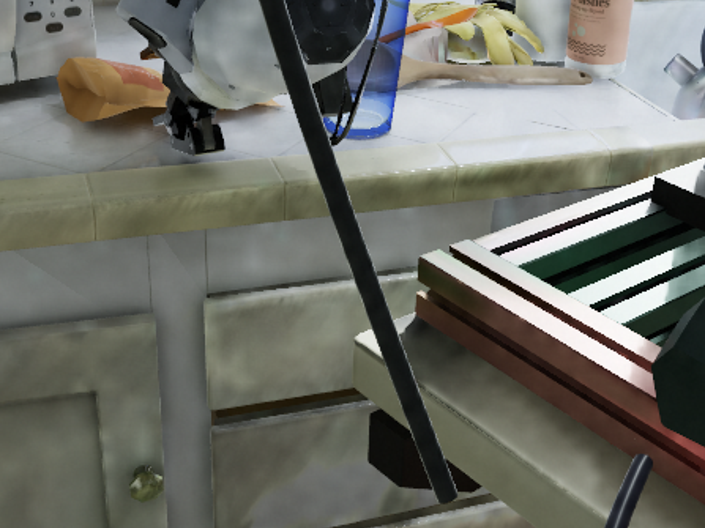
the yellow rubber gloves at <462, 48> distance to camera: 120.6 centimeters
farther from lens, the orange sachet at <98, 98> or the wooden spoon at <559, 74>: The wooden spoon
the soap bottle at <596, 32> distance from viewpoint: 117.1 centimeters
further back: point <261, 451> or point <518, 435>: Point <261, 451>
nearer to lens (point <510, 252> / point <235, 282>): Point <510, 252>
point <115, 462> farther than point <582, 427> by: 46.6 centimeters
the soap bottle at <596, 32> to point <518, 435> dist: 74.4 centimeters
